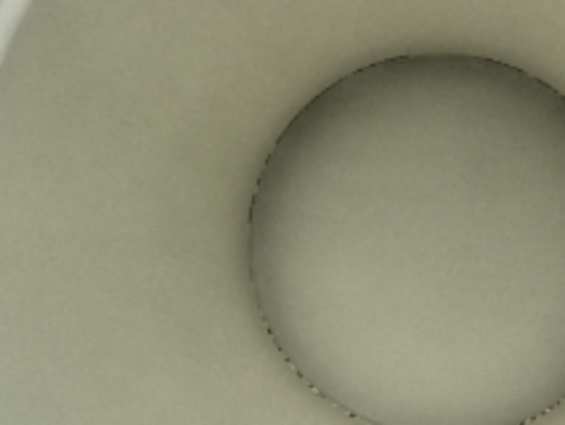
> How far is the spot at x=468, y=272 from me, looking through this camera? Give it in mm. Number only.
166
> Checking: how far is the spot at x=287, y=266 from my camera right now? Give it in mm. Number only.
170
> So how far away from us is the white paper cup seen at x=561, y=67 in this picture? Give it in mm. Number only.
158
